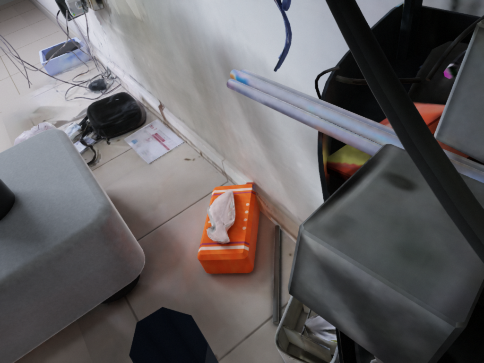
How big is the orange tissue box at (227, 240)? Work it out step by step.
Real span ≈ 22.7 cm
Opposite edges: (224, 273), (234, 185)
Apparent span = √((234 - 224)² + (273 - 185)²) = 89 px
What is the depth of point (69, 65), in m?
1.956
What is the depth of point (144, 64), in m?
1.248
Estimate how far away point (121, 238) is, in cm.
79.6
